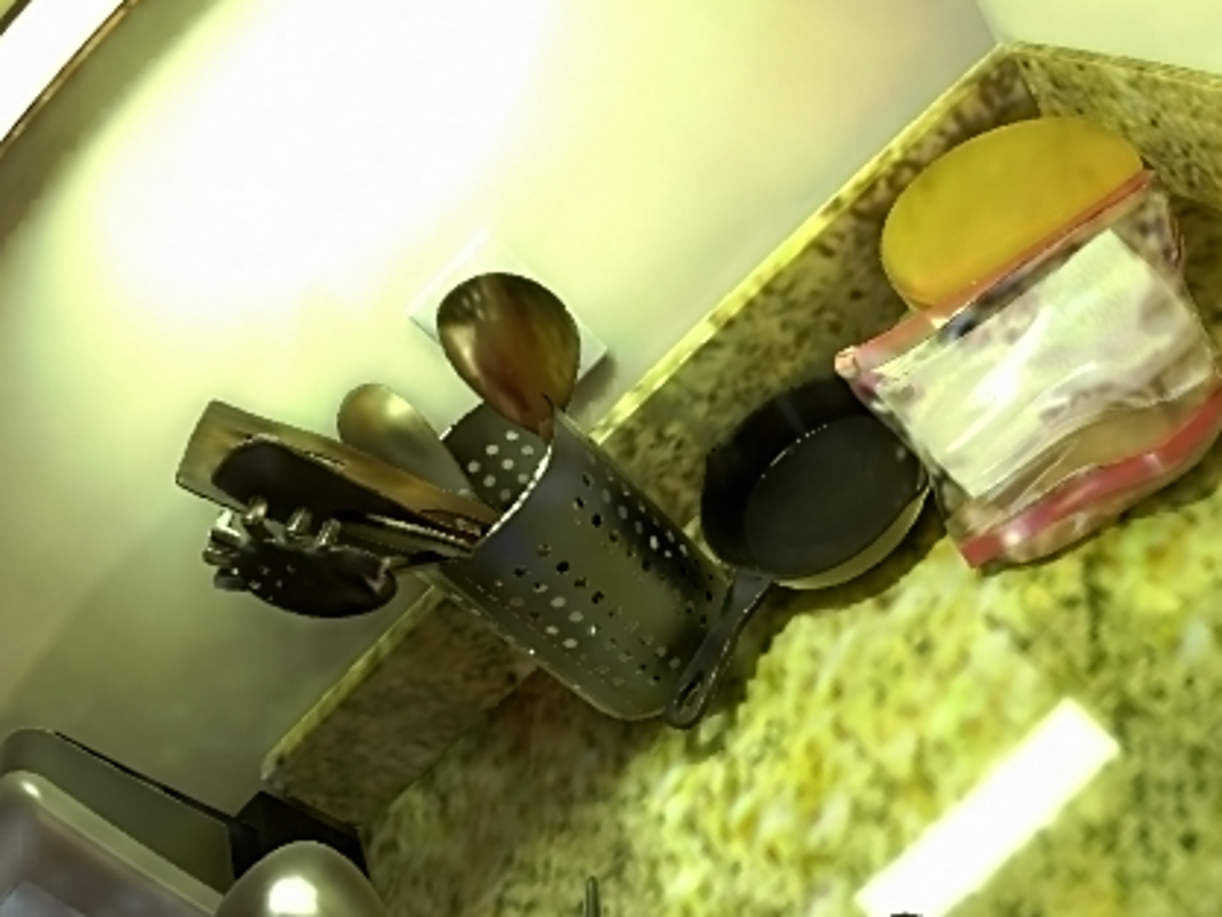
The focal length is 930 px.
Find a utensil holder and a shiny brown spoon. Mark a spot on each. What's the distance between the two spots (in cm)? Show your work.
Utensil holder: at (581, 663), depth ≈ 52.6 cm
Shiny brown spoon: at (499, 347), depth ≈ 48.3 cm
Offset across the image ≈ 17.6 cm
Depth offset = 52.6 - 48.3 = 4.3 cm
Total distance = √(offset across the image² + depth offset²) = √(17.6² + 4.3²) = 18.1 cm
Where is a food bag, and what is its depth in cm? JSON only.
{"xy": [1059, 405], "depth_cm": 41.5}
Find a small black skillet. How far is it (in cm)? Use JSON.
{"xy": [801, 449], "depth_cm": 60.6}
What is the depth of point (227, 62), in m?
0.417
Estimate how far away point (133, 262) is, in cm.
45.5
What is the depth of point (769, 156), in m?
0.546
